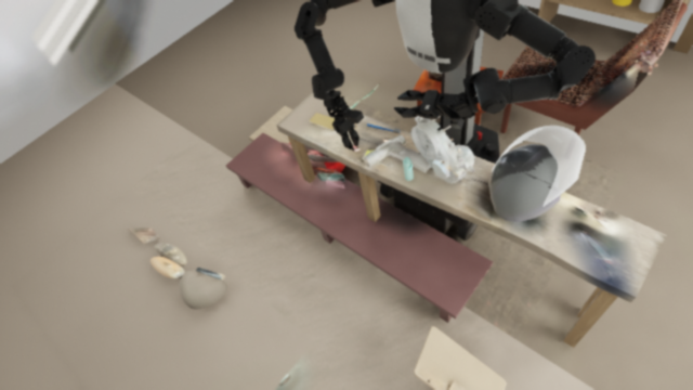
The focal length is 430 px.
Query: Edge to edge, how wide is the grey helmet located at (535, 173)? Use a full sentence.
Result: The width across the grey helmet located at (535, 173) works out to 0.27 m.
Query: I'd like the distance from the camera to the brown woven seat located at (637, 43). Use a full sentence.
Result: The camera is separated from the brown woven seat located at (637, 43) by 2.11 m.
